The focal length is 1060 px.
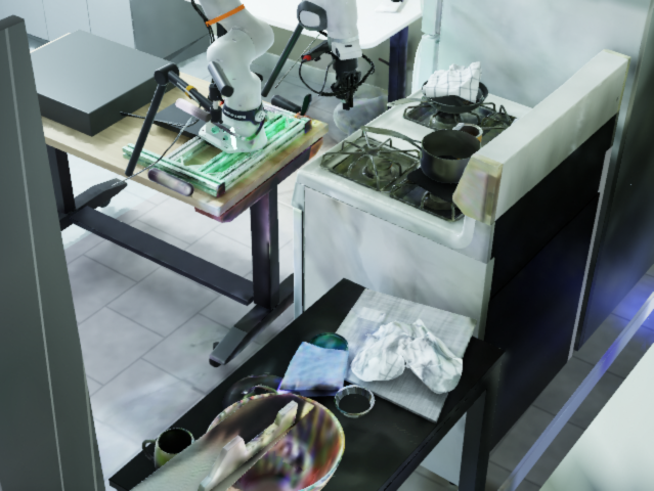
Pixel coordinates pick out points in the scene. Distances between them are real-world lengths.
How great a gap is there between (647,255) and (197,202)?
1.816 m

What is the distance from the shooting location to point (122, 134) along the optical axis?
353.4cm

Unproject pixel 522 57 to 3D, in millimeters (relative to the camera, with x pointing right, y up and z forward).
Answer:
(612, 588, 3308)

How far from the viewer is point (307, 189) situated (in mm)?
3029

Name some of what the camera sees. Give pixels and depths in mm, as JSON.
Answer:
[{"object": "frying pan", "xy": [483, 87], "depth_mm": 3306}, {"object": "crumpled white cloth", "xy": [445, 366], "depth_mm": 2560}, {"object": "blue cloth", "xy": [320, 372], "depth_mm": 2571}, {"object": "stove grate", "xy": [363, 135], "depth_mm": 3194}, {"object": "pot", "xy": [431, 148], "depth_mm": 2987}]

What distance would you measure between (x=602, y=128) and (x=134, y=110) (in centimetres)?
157.9

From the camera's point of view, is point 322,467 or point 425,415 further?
point 425,415

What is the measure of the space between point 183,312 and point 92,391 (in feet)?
1.628

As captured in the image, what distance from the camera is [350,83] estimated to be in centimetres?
304.7

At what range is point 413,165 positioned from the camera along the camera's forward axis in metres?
3.068

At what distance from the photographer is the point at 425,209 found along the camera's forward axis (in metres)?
2.929

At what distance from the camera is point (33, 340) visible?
1208mm

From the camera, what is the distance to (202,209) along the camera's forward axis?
3.241 metres

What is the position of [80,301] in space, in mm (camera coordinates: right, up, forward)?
(-931, -211, 3987)

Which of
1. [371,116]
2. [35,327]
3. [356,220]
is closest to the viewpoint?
[35,327]

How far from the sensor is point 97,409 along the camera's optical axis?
3529 mm

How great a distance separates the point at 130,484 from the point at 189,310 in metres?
1.657

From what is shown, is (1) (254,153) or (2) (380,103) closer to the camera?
(1) (254,153)
